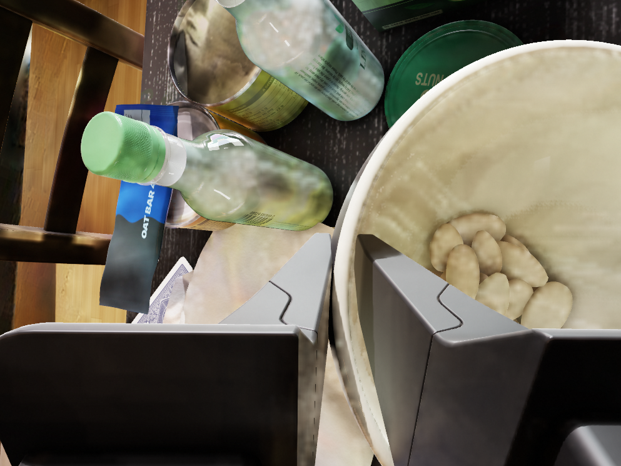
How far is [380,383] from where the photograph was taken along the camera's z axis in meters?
0.088

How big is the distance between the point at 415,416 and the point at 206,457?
38 mm

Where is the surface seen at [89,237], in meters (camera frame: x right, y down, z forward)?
(-0.386, 0.008, 0.759)

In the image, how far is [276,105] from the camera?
0.973ft

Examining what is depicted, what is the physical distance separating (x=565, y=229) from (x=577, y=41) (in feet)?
0.225

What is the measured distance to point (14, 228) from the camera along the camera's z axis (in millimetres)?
675

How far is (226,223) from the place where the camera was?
31.1 cm

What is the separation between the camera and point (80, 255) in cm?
75.3

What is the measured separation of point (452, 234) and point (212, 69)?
0.208 m

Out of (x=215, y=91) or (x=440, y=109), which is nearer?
(x=440, y=109)

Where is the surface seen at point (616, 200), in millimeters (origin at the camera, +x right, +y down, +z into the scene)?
(94, -10, 133)

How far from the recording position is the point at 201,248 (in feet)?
1.169

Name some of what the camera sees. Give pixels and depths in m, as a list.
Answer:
- snack packet [136, 274]: 0.289 m
- beige oval nut [516, 267]: 0.147 m

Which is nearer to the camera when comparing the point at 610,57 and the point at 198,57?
the point at 610,57

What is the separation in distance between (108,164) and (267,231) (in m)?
0.154

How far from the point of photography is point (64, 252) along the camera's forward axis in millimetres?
730

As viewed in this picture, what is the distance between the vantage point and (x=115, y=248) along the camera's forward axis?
29.8 centimetres

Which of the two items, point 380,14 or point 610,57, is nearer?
point 610,57
